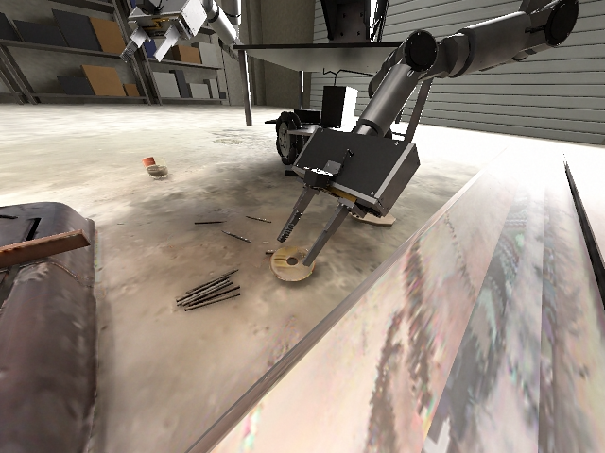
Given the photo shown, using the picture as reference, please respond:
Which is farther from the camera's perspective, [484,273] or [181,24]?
[181,24]

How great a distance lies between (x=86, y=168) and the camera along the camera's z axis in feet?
2.098

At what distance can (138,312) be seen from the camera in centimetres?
23.9

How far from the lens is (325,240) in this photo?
0.837ft

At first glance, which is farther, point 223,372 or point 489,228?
point 489,228

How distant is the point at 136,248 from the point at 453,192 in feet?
2.736

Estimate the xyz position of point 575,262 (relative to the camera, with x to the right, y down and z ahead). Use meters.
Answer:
(0.407, 0.054, 0.283)

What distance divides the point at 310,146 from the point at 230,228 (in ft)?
0.753

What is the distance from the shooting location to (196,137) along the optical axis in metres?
1.131

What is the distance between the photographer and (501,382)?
15.2 cm

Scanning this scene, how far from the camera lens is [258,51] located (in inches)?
19.53

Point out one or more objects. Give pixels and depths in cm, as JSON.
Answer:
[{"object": "yellow small disc", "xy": [277, 260], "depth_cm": 29.2}, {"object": "clear cup", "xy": [159, 163], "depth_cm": 56.8}]

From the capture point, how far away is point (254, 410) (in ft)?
0.350

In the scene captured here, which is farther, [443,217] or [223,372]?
[443,217]

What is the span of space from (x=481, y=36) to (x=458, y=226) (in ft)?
0.894

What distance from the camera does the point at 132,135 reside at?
1.100m

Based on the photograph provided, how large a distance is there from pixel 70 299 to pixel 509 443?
0.402m

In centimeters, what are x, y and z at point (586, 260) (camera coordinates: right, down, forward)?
(43.5, 5.1, 29.0)
